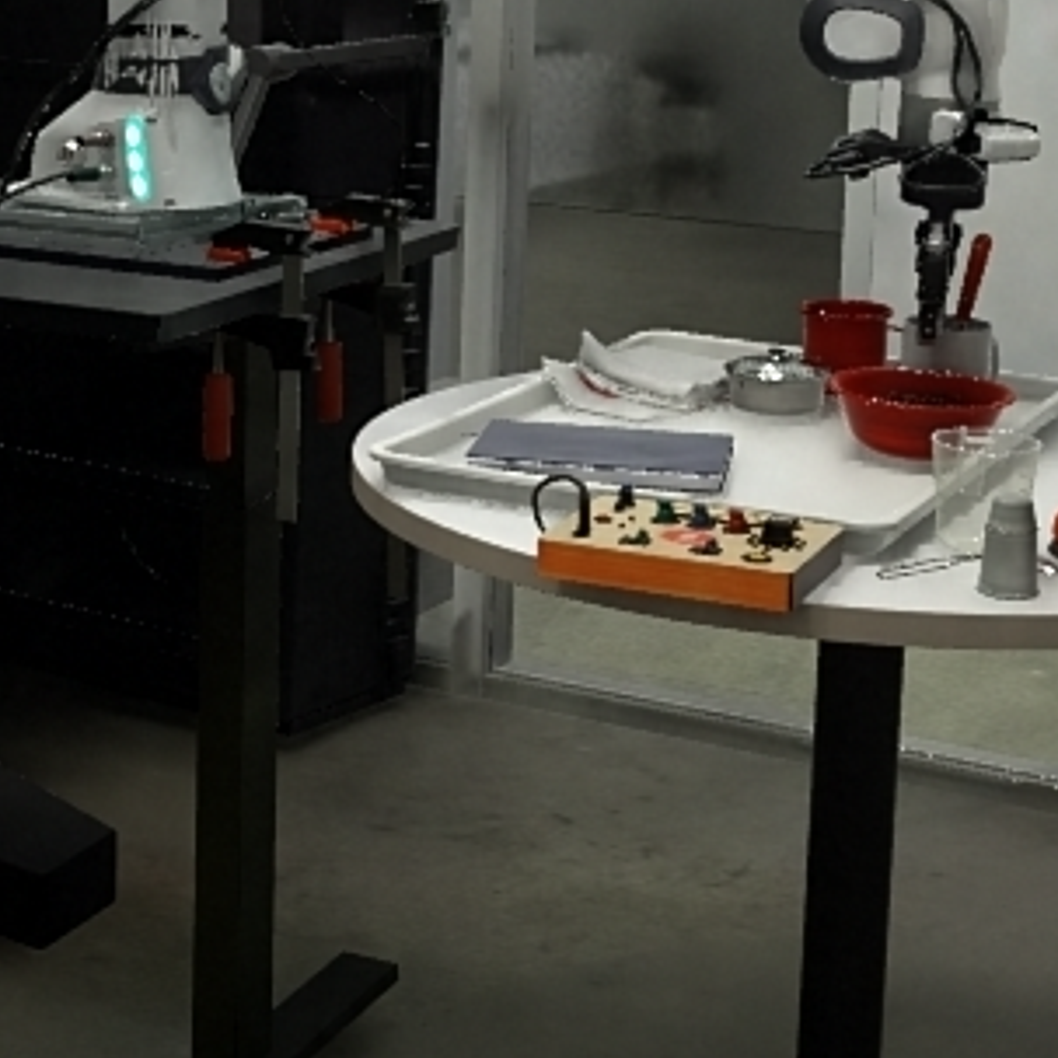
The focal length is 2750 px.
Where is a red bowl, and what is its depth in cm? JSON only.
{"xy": [860, 389], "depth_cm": 247.3}
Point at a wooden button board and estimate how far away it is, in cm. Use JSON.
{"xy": [682, 539], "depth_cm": 202.6}
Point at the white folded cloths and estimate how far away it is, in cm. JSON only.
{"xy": [679, 375], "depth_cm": 262.5}
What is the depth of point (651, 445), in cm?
234.3
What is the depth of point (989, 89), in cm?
241.9
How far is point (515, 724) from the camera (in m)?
3.936
